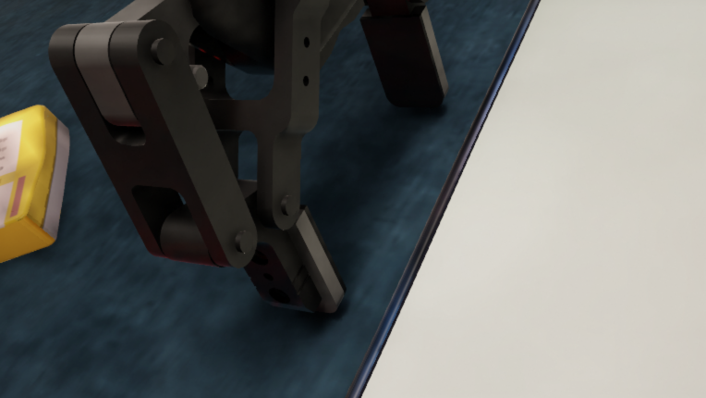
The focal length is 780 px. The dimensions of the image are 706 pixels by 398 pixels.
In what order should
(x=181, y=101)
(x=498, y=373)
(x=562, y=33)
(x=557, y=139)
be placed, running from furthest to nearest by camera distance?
1. (x=562, y=33)
2. (x=557, y=139)
3. (x=498, y=373)
4. (x=181, y=101)

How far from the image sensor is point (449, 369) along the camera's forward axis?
193mm

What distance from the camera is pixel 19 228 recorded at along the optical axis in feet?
0.934

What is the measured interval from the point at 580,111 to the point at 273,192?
4.49 inches

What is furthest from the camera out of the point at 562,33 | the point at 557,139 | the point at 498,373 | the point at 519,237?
the point at 562,33

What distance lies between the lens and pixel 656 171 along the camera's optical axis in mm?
220

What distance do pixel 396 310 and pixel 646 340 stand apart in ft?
0.208

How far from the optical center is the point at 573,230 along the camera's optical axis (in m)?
0.213

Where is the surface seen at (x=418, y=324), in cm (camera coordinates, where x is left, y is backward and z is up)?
(-1.7, -20.6, -3.3)

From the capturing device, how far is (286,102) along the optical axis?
0.181 m

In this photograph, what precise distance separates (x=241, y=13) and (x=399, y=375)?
0.096 m

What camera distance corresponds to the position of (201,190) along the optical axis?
0.533 feet

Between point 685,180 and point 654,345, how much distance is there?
56 mm

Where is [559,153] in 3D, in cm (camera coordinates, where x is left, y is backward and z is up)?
(-6.3, -23.7, 1.4)

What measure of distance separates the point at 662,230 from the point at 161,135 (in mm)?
131

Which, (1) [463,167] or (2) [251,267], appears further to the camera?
(1) [463,167]

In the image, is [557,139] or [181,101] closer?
[181,101]

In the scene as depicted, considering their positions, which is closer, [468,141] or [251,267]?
[251,267]

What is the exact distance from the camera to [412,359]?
19.9 cm

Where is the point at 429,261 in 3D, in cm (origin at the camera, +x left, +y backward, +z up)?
(-2.2, -22.1, -1.8)

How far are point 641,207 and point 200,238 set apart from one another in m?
0.119

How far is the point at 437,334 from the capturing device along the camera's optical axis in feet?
0.662

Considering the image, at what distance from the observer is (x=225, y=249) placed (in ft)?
0.559
